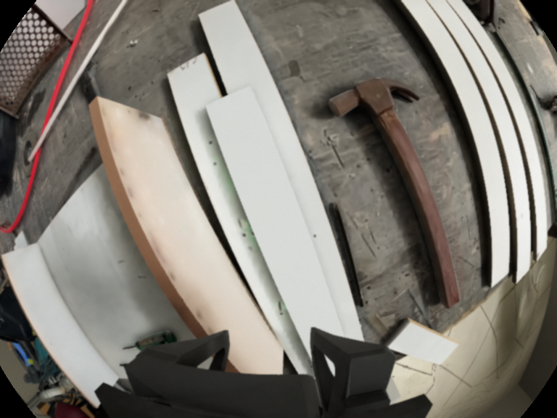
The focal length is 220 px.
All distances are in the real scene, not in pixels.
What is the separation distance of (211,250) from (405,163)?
0.874 feet

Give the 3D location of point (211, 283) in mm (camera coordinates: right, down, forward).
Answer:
(-73, 81, 223)

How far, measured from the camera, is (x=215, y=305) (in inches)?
8.15

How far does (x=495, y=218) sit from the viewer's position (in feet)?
0.810

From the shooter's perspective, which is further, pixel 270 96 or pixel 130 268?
pixel 130 268

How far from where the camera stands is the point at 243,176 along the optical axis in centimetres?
25.1

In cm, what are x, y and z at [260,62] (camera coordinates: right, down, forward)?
(-2.3, -19.2, 24.5)

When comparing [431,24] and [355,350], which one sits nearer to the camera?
[355,350]

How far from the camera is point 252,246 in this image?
0.279 m

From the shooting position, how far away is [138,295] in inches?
11.79

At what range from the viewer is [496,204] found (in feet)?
0.798

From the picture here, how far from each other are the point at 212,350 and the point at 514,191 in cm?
50.4

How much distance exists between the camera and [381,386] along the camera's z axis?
0.063m

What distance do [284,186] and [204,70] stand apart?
196 mm

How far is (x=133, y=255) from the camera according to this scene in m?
0.290

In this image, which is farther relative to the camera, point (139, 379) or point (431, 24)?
point (431, 24)

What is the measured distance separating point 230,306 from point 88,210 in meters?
0.303
